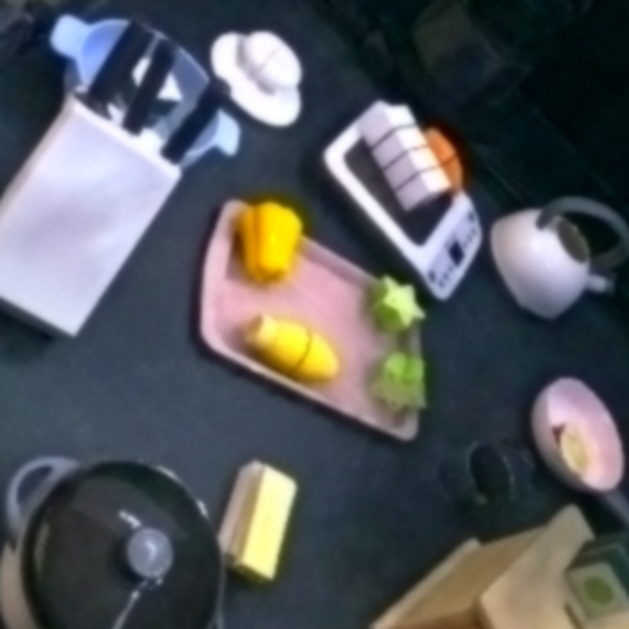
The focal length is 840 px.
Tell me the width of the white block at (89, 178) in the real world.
3.2 inches.
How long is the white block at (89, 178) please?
5.1 inches.
